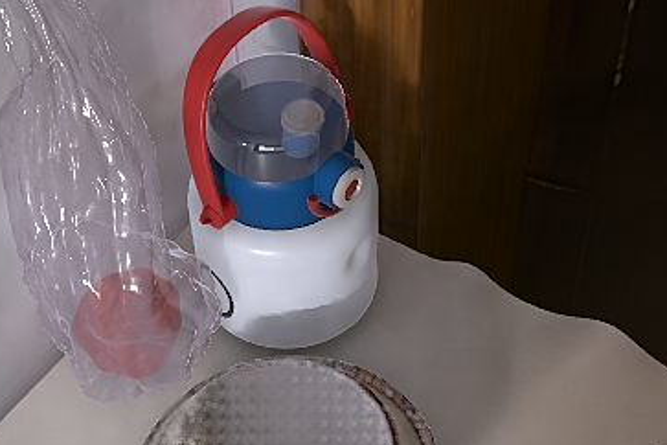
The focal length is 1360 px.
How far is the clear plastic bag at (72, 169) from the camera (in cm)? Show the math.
True size: about 8.2 cm
Edges: (5, 200), (150, 135)
Size in the image = sqrt((150 - 5)^2 + (200 - 135)^2) = 159 px
Depth = focal length * true size / size in the image = 1360 * 8.2 / 159 = 70.1 cm
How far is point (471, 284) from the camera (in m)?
0.793
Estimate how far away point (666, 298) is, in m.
1.297
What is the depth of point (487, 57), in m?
0.830
